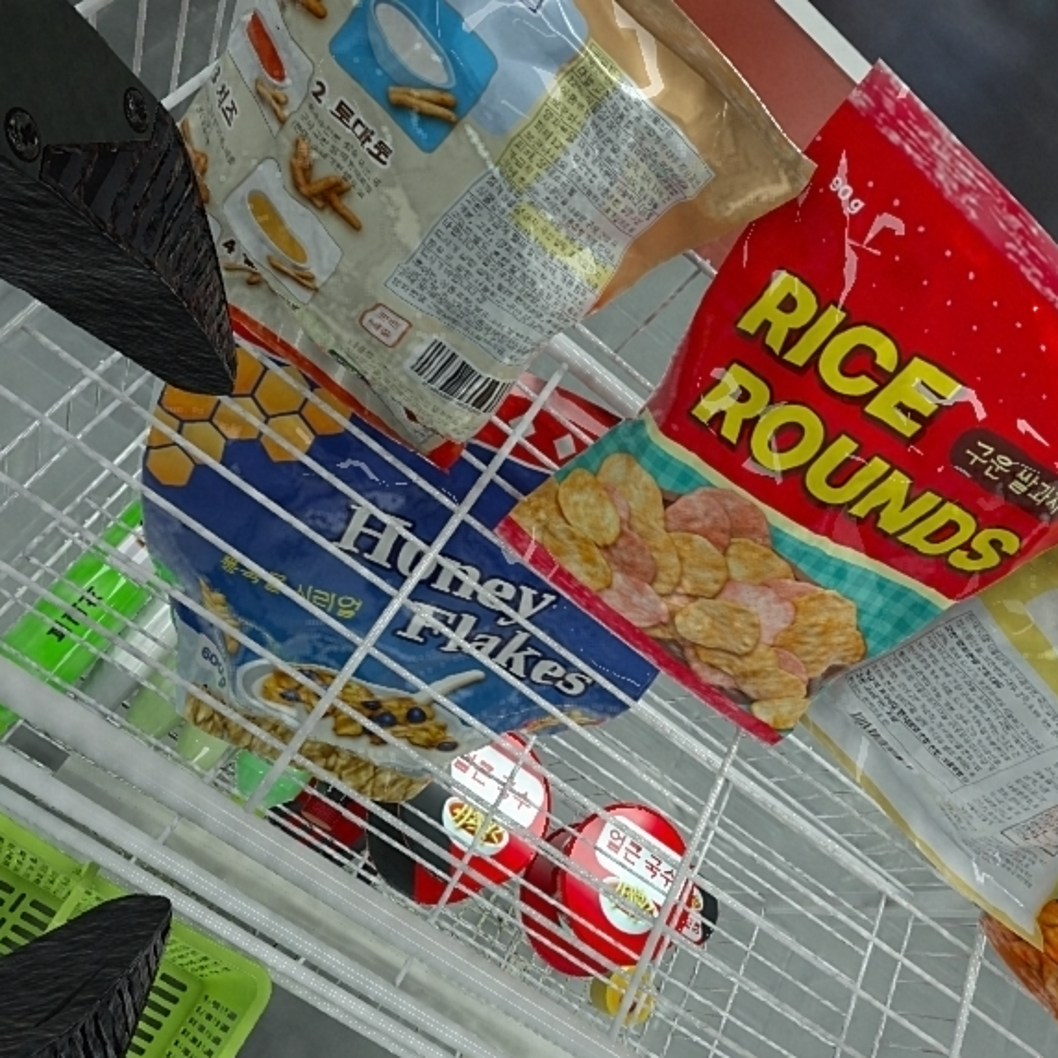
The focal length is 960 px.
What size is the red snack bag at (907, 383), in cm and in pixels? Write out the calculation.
Actual span ≈ 21.6 cm
Opposite edges: (639, 652), (1052, 239)
Span in pixels = √((1052 - 639)² + (652 - 239)²) = 584 px
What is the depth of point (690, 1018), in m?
0.380
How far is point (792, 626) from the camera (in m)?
0.369
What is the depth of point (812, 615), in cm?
36.6
